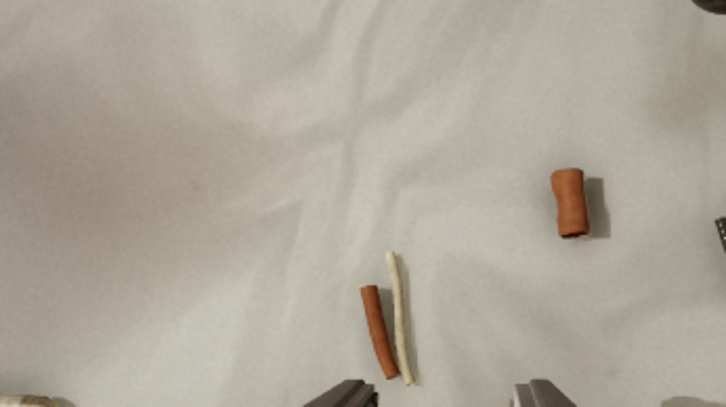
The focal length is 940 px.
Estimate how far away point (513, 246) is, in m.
0.245
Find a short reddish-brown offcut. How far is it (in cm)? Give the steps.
Position in the image: (571, 215)
Edges: (565, 170), (576, 236)
Apparent size = √((576 − 565)² + (236 − 170)²) = 67 px
True size ≈ 1.7 cm
Depth = focal length × true size ÷ apparent size = 940 × 1.7 ÷ 67 = 23.9 cm
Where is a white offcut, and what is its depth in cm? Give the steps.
Position in the image: (401, 307)
Edges: (390, 251), (408, 385)
Apparent size = √((408 − 390)² + (385 − 251)²) = 135 px
True size ≈ 3.4 cm
Depth = focal length × true size ÷ apparent size = 940 × 3.4 ÷ 135 = 23.7 cm
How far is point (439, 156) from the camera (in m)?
0.254
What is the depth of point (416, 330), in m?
0.238
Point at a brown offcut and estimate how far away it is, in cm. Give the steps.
Position in the image: (372, 294)
Edges: (366, 285), (392, 379)
Apparent size = √((392 − 366)² + (379 − 285)²) = 98 px
True size ≈ 2.4 cm
Depth = focal length × true size ÷ apparent size = 940 × 2.4 ÷ 98 = 23.0 cm
